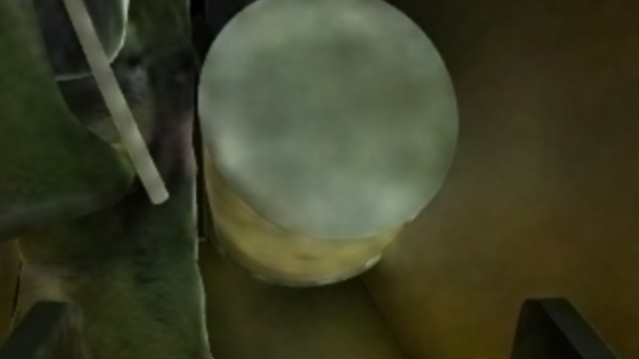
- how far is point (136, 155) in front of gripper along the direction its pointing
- approx. 0.8 centimetres
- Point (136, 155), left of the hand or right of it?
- left
